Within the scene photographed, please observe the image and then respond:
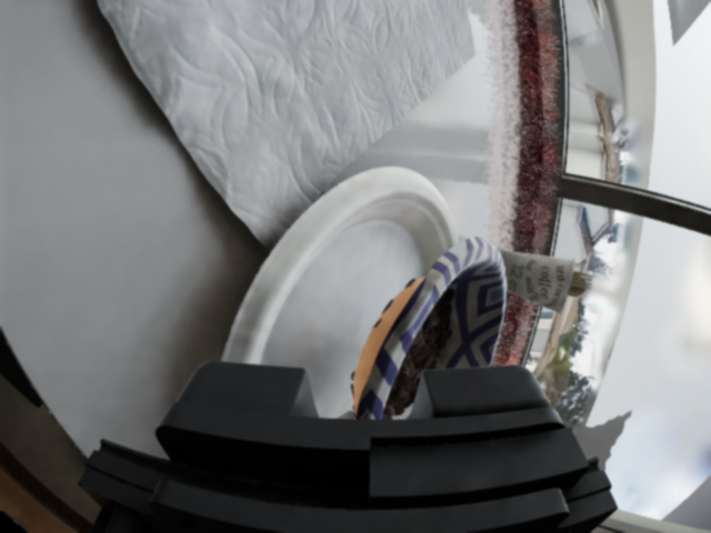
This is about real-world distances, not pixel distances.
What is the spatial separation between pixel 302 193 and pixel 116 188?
77mm

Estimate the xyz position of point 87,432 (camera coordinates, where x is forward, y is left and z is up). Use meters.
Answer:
(0.079, 0.097, -0.060)

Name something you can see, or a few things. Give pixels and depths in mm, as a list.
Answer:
- red tinsel garland (529, 240): 516 mm
- coffee cup (534, 284): 416 mm
- patterned paper bowl (469, 304): 207 mm

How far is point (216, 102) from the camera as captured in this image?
0.09m

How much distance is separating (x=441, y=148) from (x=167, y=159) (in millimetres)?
199

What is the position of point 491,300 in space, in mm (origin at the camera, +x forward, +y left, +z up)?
(201, -89, -22)

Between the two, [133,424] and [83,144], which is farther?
[133,424]

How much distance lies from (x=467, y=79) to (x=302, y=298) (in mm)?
238

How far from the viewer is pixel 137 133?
7.9cm

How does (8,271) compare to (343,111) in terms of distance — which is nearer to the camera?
(8,271)

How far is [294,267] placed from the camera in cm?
11.6

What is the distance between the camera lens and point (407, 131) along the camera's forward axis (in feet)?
0.63

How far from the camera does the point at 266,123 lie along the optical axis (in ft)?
0.37

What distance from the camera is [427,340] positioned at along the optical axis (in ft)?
0.64

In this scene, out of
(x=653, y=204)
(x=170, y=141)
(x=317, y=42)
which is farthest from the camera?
(x=653, y=204)

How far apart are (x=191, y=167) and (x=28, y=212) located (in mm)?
57

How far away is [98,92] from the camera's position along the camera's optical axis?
0.07 meters

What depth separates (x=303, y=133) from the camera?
5.06 inches
